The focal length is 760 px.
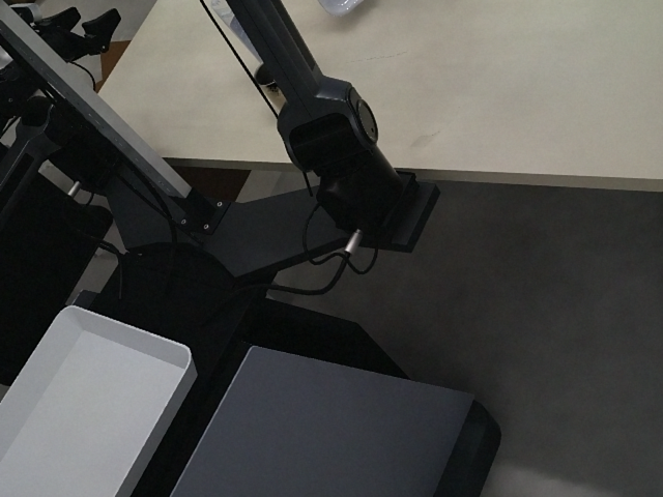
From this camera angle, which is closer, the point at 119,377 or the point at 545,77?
the point at 545,77

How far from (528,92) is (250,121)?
48.0cm

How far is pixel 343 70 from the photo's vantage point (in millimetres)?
1220

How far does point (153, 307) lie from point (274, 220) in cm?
22.5

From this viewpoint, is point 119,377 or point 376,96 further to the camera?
point 376,96

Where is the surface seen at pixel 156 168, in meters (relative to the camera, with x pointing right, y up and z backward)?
(-0.236, 0.109, -1.036)

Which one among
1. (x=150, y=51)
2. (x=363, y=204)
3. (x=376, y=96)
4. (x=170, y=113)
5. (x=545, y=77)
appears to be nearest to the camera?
(x=363, y=204)

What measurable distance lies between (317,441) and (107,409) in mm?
304

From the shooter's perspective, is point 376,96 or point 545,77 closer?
point 545,77

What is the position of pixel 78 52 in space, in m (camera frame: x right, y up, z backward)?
(-0.412, 0.320, -1.245)

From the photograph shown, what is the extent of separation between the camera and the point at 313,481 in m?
1.134

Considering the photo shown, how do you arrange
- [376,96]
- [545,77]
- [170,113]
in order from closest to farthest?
[545,77] < [376,96] < [170,113]

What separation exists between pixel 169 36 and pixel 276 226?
2.320 ft

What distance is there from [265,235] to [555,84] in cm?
43.1

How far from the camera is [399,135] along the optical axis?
3.530 feet

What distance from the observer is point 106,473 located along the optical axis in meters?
0.982

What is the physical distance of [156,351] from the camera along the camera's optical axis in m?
1.041

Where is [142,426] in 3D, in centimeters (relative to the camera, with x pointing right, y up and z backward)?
(-24.6, -23.2, -99.7)

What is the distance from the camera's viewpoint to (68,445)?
3.415 feet

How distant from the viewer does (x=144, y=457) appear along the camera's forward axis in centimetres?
94.2

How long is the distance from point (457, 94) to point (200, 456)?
0.589 m

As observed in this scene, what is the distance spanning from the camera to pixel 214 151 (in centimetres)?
127.7

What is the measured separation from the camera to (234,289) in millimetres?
1059
